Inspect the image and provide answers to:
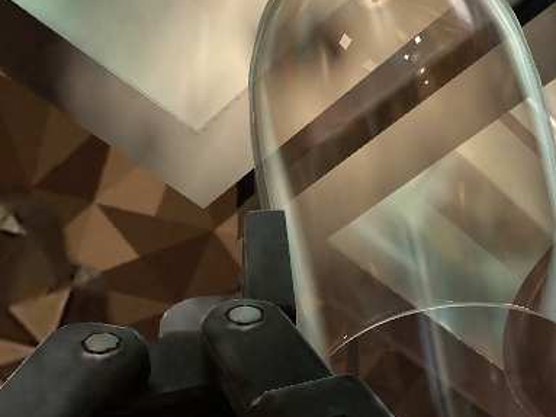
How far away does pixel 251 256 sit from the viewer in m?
0.14

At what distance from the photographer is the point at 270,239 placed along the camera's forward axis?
0.494ft

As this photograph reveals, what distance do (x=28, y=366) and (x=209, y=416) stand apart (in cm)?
2.4

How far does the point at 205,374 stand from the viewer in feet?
0.39

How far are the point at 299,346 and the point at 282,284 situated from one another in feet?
0.07

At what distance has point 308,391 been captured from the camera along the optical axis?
0.10 m

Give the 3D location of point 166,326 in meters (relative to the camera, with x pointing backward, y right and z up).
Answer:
(-0.131, -0.016, -0.016)

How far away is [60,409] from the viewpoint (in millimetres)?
103

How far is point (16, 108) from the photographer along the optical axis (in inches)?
80.52

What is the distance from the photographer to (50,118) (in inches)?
81.39

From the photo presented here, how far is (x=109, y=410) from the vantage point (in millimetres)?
109

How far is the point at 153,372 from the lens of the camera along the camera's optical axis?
0.394ft

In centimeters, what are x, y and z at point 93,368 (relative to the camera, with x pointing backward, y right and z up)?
(-11.1, -2.2, -1.9)

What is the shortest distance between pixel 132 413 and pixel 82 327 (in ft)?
0.04

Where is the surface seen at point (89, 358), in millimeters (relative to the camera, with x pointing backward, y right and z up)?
(-113, -23, -18)
